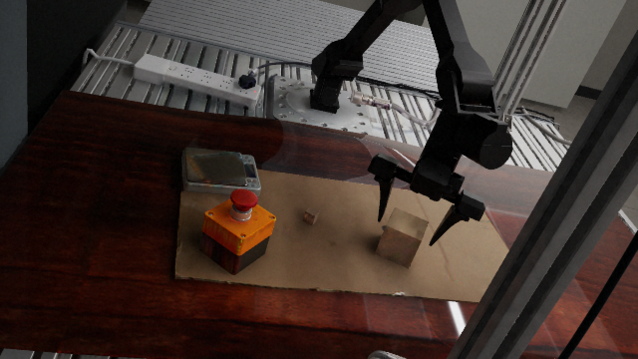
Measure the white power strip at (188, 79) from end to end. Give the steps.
Physical span ≈ 26.5 cm
Opposite edges: (134, 64), (258, 99)
Span in pixels = √((258 − 134)² + (99 − 64)²) = 129 px
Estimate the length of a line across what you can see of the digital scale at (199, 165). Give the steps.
Physical span ≈ 12.7 cm
Opposite edges: (182, 169), (258, 175)
Span in pixels = √((258 − 182)² + (175 − 169)²) = 76 px
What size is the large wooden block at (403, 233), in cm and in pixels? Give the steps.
Physical span ≈ 8.2 cm
Opposite edges: (391, 261), (412, 214)
Span in pixels = √((412 − 391)² + (261 − 214)²) = 51 px
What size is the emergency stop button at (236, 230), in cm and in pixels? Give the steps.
Physical span ≈ 10.2 cm
Opposite edges: (208, 257), (262, 208)
Span in pixels = √((262 − 208)² + (257 − 208)²) = 73 px
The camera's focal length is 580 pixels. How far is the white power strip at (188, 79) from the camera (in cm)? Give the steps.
Depth = focal length × physical span ÷ span in pixels = 580 × 26.5 ÷ 129 = 119.1 cm
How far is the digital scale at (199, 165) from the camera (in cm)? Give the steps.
Depth = focal length × physical span ÷ span in pixels = 580 × 12.7 ÷ 76 = 96.9 cm
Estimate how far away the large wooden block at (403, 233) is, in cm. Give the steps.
Depth = focal length × physical span ÷ span in pixels = 580 × 8.2 ÷ 51 = 93.3 cm
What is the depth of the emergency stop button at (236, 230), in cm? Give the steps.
Depth = focal length × physical span ÷ span in pixels = 580 × 10.2 ÷ 73 = 81.0 cm
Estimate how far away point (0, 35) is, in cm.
78.7
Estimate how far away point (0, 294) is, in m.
0.684
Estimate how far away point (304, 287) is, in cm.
82.2
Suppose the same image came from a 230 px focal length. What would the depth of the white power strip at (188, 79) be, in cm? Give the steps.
Depth = focal length × physical span ÷ span in pixels = 230 × 26.5 ÷ 129 = 47.2 cm
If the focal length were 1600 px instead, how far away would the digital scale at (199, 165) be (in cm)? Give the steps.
Depth = focal length × physical span ÷ span in pixels = 1600 × 12.7 ÷ 76 = 267.4 cm
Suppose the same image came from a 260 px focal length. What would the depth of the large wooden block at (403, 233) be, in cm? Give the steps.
Depth = focal length × physical span ÷ span in pixels = 260 × 8.2 ÷ 51 = 41.8 cm
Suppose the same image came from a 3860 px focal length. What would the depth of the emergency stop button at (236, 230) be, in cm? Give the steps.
Depth = focal length × physical span ÷ span in pixels = 3860 × 10.2 ÷ 73 = 539.3 cm
